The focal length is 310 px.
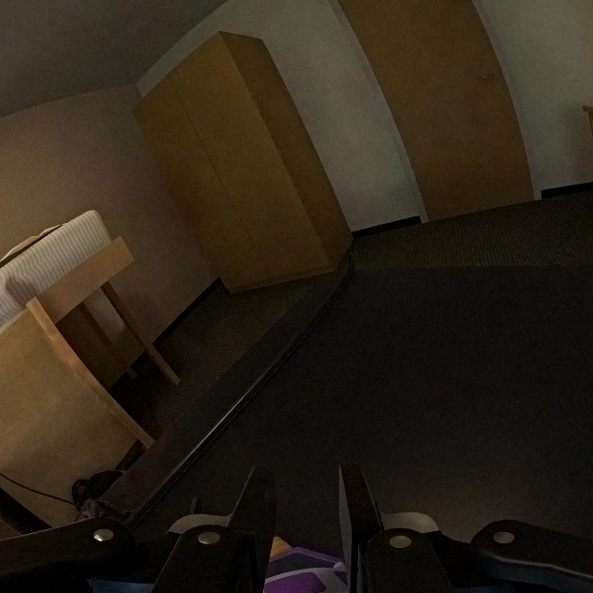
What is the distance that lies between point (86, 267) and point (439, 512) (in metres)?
1.347

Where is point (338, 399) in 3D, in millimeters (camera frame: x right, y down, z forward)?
(42, 104, 302)

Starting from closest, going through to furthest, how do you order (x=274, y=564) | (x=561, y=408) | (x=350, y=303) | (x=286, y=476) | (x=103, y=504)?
(x=274, y=564), (x=561, y=408), (x=286, y=476), (x=103, y=504), (x=350, y=303)

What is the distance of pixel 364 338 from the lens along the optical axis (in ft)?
1.206

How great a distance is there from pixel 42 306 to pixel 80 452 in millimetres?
573

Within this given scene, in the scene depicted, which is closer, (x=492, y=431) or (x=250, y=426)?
(x=492, y=431)

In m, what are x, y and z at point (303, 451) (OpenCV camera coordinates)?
(0.006, 0.141, 0.264)

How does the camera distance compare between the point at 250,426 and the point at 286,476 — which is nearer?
the point at 286,476

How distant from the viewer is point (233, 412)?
0.340 m

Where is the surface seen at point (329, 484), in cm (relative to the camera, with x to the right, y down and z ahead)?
(2.5, 15.2, 22.2)

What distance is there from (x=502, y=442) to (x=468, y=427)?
3.2 cm

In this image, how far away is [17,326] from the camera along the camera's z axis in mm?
812

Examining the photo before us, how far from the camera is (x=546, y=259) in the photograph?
1.278 m

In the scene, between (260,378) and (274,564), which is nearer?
(274,564)

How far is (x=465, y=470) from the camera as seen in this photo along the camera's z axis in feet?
0.585

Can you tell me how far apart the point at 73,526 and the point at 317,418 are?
27.5 centimetres

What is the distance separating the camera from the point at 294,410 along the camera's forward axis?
1.034 feet

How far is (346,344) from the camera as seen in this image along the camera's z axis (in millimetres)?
375

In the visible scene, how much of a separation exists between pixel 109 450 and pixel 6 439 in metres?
0.440

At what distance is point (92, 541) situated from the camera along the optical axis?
3.4 cm

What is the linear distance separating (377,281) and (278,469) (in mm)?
315

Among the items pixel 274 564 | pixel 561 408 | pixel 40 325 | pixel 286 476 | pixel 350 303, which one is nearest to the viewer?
pixel 274 564

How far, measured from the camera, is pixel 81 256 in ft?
3.508
